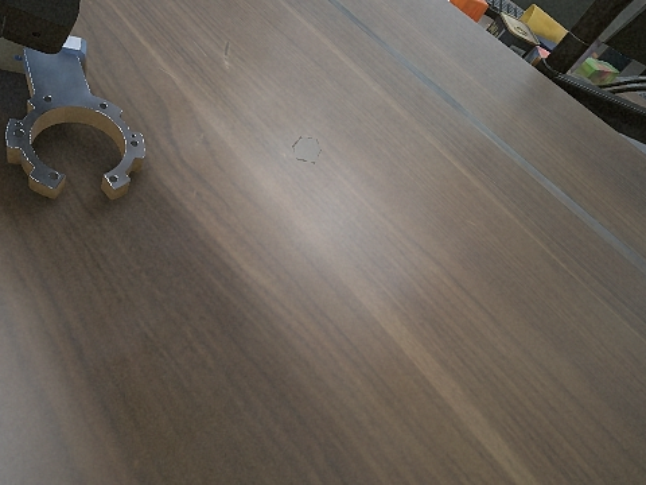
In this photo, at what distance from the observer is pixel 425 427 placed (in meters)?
0.209

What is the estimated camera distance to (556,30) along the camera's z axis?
41.20 inches

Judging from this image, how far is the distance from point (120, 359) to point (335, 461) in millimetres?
91

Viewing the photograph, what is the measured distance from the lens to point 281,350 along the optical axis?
201 millimetres

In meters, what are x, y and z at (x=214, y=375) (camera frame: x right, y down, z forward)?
(-0.043, 0.052, 0.181)

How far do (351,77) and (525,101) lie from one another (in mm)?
244

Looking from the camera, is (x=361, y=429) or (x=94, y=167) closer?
(x=361, y=429)

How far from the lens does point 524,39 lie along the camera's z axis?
77.6cm

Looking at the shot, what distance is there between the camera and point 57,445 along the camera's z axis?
143 millimetres

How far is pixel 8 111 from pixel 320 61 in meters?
0.249

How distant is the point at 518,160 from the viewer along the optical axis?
0.430m

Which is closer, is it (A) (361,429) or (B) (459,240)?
(A) (361,429)

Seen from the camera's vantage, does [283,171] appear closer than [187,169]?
No

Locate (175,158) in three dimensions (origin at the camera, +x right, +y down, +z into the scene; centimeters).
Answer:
(-8.0, -4.6, 24.8)

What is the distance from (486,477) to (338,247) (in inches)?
4.98

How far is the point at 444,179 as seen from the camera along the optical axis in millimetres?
354

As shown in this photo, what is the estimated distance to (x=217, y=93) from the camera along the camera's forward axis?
30.2 centimetres

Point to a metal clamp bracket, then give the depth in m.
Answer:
(46, 76), 0.213 m
